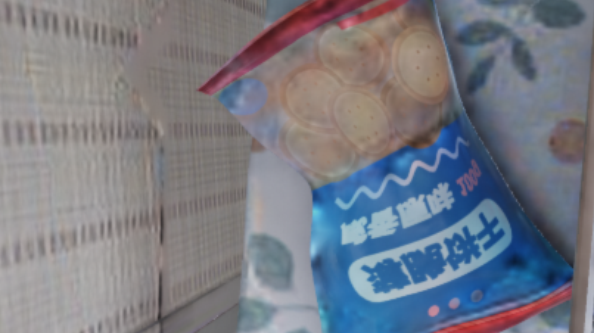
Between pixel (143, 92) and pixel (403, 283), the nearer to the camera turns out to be pixel (403, 283).
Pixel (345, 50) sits 32 centimeters from the camera.
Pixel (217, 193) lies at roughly 67 centimeters from the camera.
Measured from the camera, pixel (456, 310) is 31 centimeters away.
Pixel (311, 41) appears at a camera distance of 33 centimeters.
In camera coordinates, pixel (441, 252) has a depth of 30 centimeters.
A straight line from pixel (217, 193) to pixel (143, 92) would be 16 centimeters long.
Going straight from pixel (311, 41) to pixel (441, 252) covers 11 centimeters.
